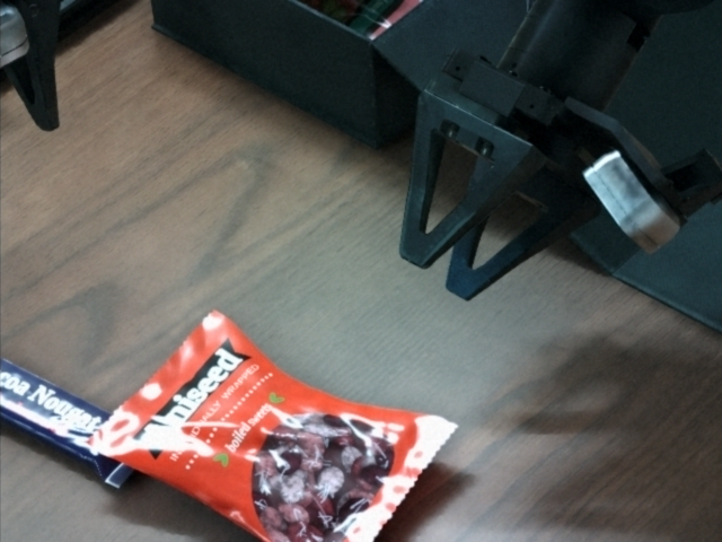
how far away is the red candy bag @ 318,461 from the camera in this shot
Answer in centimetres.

134 centimetres

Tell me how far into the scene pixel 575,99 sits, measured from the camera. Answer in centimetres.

132 centimetres

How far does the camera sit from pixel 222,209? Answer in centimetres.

150 centimetres

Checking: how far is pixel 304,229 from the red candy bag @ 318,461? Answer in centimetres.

19 centimetres

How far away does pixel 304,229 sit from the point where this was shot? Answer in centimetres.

149 centimetres

